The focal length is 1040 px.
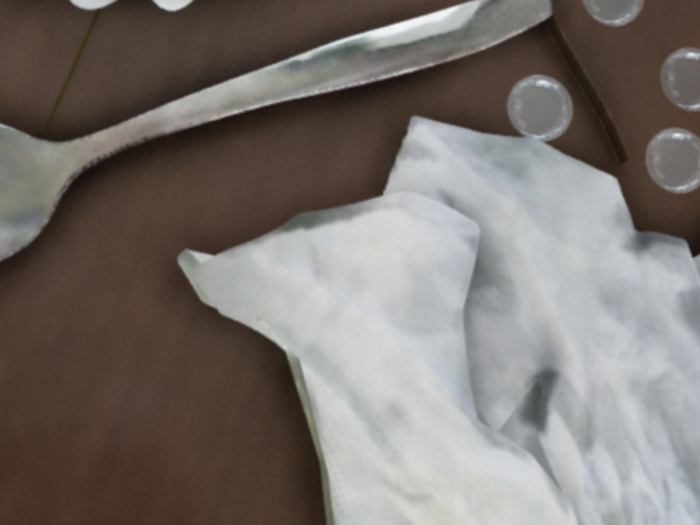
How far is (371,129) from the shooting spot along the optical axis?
286mm

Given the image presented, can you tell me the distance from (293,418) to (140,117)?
3.37 inches

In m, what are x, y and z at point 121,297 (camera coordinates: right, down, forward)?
(-0.058, 0.009, 0.261)

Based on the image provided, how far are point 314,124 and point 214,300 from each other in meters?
0.069

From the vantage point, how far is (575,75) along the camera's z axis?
11.89 inches

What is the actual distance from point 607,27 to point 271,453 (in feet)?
0.524

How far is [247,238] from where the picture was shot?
27.1 centimetres

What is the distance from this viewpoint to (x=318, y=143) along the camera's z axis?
0.922ft

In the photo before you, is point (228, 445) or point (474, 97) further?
point (474, 97)

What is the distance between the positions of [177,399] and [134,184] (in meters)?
0.056

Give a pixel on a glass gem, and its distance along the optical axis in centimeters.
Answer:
(534,95), 29.0 centimeters

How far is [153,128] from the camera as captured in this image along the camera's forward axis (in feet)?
0.846

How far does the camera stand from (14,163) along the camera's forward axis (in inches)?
10.10

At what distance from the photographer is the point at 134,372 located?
0.258m

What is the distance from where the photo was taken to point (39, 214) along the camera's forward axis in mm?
254

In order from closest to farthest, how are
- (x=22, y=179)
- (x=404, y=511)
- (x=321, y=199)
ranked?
(x=404, y=511) → (x=22, y=179) → (x=321, y=199)

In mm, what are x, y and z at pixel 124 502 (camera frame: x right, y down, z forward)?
(-55, 58, 252)

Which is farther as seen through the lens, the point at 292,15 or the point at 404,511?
the point at 292,15
